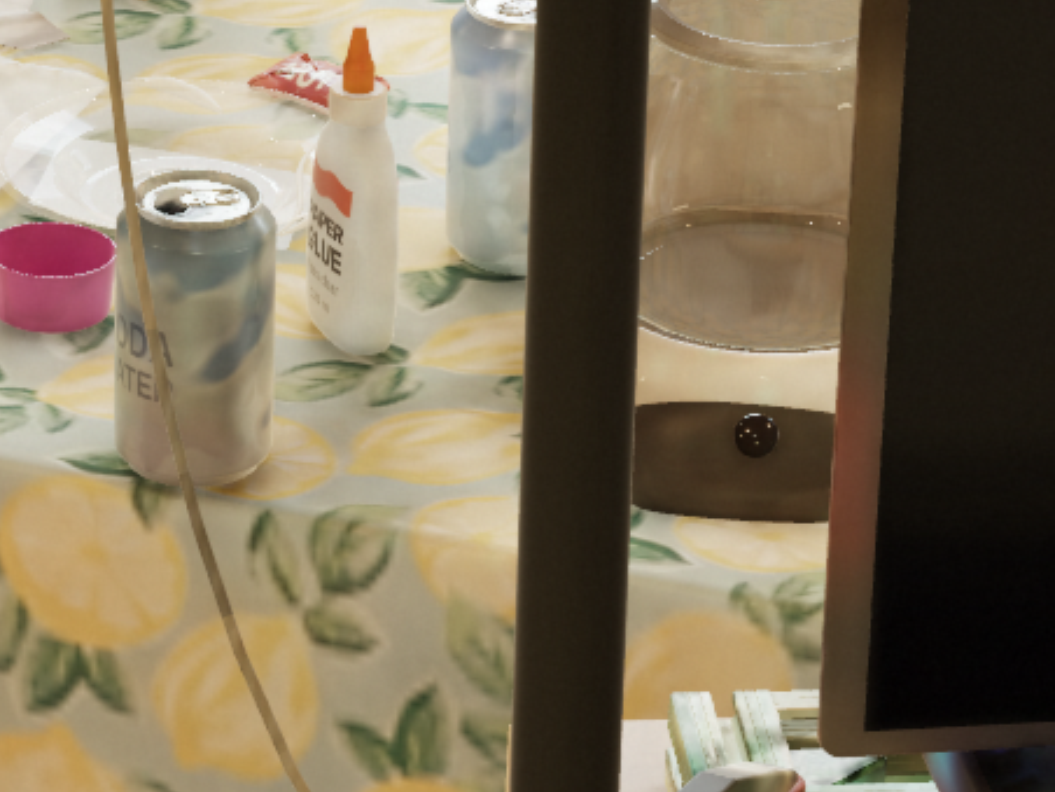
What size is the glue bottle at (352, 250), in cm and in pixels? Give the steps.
True size ≈ 10.2 cm
Edges: (352, 126), (352, 354)
Apparent size = 354 - 126 = 228 px
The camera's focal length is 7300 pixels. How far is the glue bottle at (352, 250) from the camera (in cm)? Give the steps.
Distance from the camera = focal length · true size / apparent size = 7300 · 10.2 / 228 = 326.6 cm
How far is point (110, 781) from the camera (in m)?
3.102
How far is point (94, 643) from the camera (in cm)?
307.9
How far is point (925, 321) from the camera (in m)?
2.172
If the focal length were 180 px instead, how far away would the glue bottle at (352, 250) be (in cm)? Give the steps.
Distance from the camera = focal length · true size / apparent size = 180 · 10.2 / 228 = 8.1 cm
